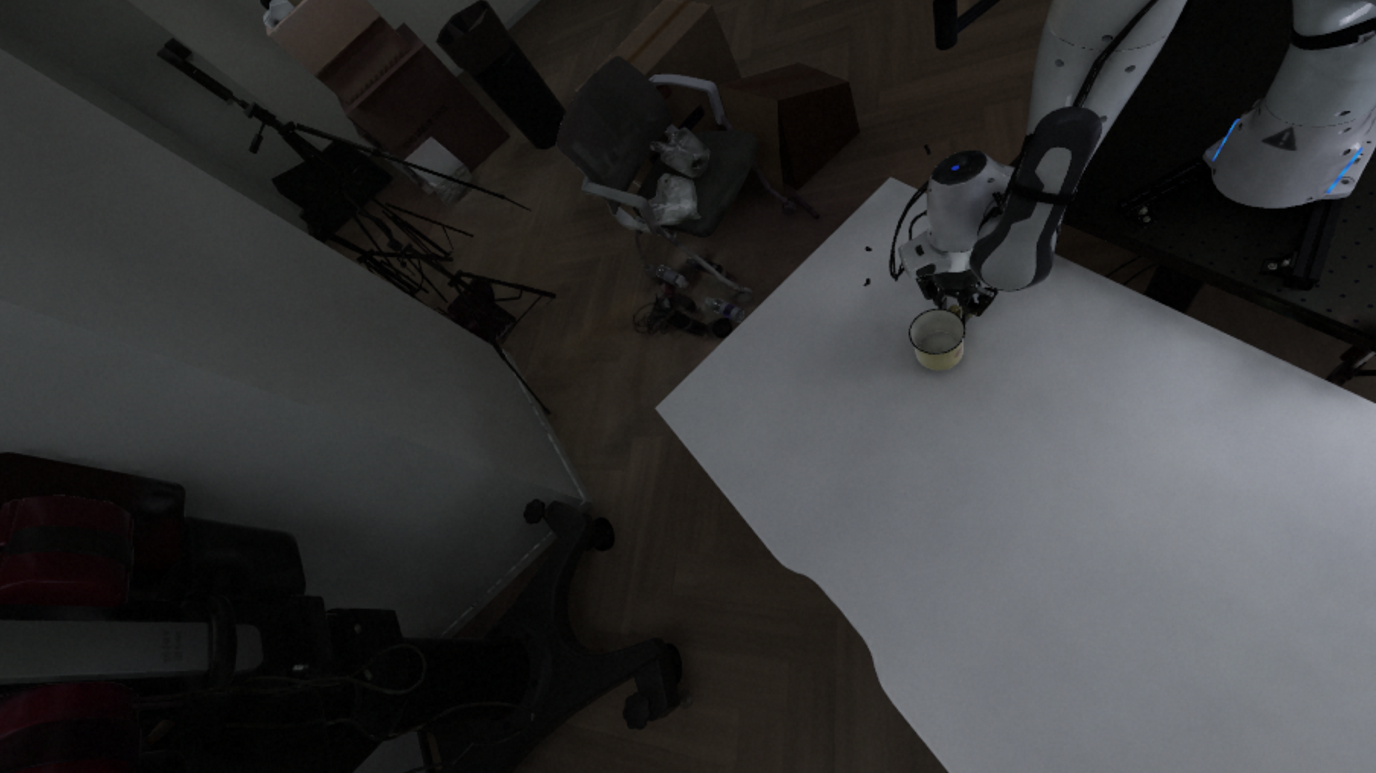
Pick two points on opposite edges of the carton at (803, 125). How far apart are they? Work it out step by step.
True size: about 45.9 cm
Opposite edges: (768, 71), (827, 162)
Size in the image = sqrt((827 - 768)^2 + (162 - 71)^2) = 108 px
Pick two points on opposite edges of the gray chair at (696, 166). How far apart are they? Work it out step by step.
True size: about 60.2 cm
Opposite edges: (621, 224), (744, 131)
Size in the image = sqrt((744 - 621)^2 + (224 - 131)^2) = 154 px
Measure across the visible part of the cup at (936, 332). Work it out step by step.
True size: about 11.8 cm
Opposite edges: (932, 308), (944, 369)
Size in the image = sqrt((944 - 932)^2 + (369 - 308)^2) = 62 px
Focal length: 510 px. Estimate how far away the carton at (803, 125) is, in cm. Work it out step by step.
Distance from the camera = focal length * true size / size in the image = 510 * 45.9 / 108 = 216.8 cm
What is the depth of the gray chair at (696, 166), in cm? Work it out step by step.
Distance from the camera = focal length * true size / size in the image = 510 * 60.2 / 154 = 199.4 cm
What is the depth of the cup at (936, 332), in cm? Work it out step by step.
Distance from the camera = focal length * true size / size in the image = 510 * 11.8 / 62 = 97.1 cm
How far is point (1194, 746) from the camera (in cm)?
65.7
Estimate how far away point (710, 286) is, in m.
2.305
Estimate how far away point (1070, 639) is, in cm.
74.9
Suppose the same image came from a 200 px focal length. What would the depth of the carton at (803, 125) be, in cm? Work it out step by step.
Distance from the camera = focal length * true size / size in the image = 200 * 45.9 / 108 = 85.0 cm
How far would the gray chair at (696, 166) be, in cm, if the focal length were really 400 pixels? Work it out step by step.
Distance from the camera = focal length * true size / size in the image = 400 * 60.2 / 154 = 156.4 cm
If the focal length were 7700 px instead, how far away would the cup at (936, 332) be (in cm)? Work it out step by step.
Distance from the camera = focal length * true size / size in the image = 7700 * 11.8 / 62 = 1465.5 cm
